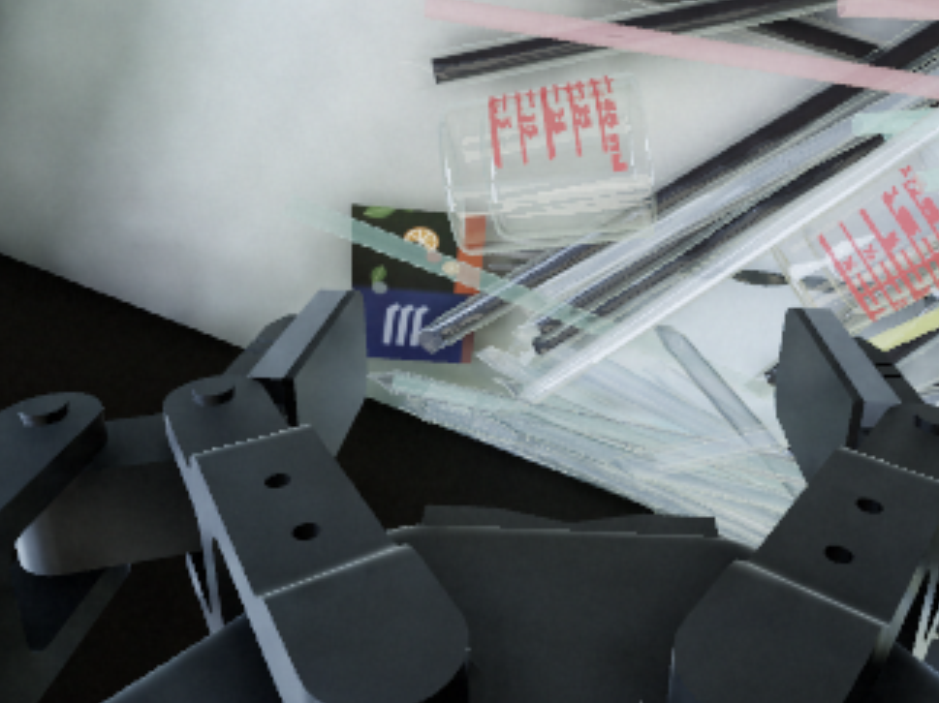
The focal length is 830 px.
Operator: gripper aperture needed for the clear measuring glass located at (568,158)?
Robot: 0.052 m.
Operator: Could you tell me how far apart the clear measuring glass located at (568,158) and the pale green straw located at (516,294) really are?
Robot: 0.061 m.
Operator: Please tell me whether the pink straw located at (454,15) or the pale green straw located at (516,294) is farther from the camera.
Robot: The pale green straw.
